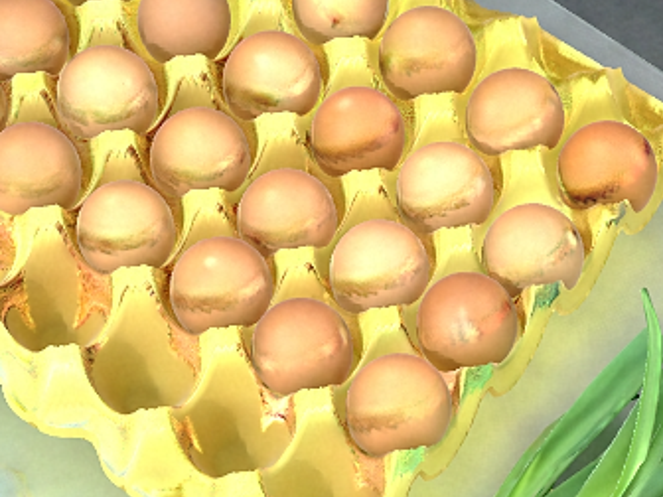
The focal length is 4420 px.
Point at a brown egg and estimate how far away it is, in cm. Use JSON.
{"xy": [221, 158], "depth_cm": 191.8}
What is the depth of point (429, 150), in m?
1.927
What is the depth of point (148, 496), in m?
1.863
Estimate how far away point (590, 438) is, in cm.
190.3
